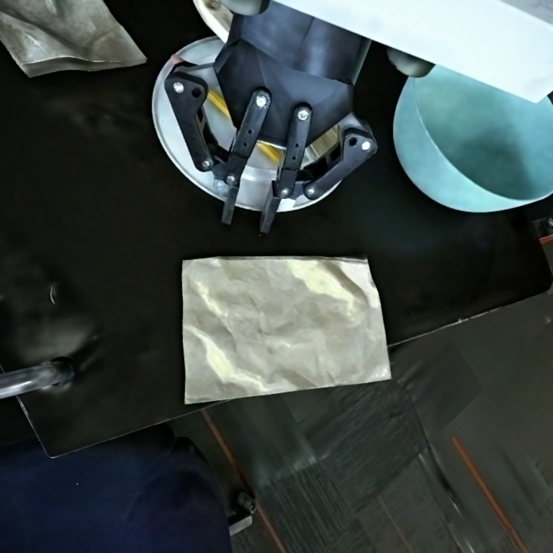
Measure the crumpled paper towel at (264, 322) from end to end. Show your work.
Real size ≈ 16.4 cm
Edges: (182, 332), (381, 310)
Size in pixels = √((381 − 182)² + (332 − 310)²) = 200 px
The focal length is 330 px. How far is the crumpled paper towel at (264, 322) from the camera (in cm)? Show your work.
Distance = focal length × real size / size in pixels = 330 × 16.4 / 200 = 27.1 cm
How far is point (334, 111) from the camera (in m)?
0.196
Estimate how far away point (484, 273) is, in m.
0.331
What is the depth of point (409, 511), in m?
0.944
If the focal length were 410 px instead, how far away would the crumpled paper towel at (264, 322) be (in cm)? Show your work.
Distance = focal length × real size / size in pixels = 410 × 16.4 / 200 = 33.6 cm
